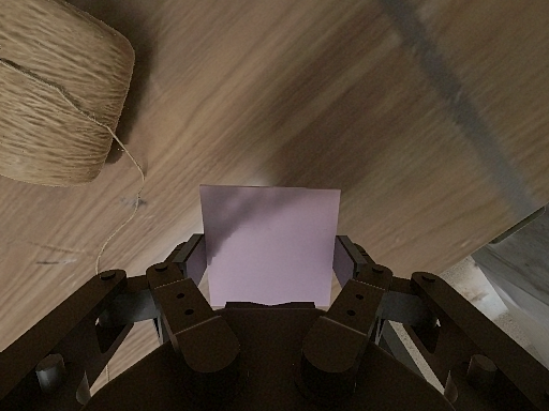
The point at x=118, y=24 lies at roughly 18.6 cm from the camera.
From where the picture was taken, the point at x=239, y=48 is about 19.2 cm away.
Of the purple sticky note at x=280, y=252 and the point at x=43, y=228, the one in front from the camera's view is the purple sticky note at x=280, y=252.
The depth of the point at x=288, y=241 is 14.5 cm.
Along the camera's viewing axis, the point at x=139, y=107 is 20.2 cm out.
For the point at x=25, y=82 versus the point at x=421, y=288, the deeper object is the point at x=25, y=82.
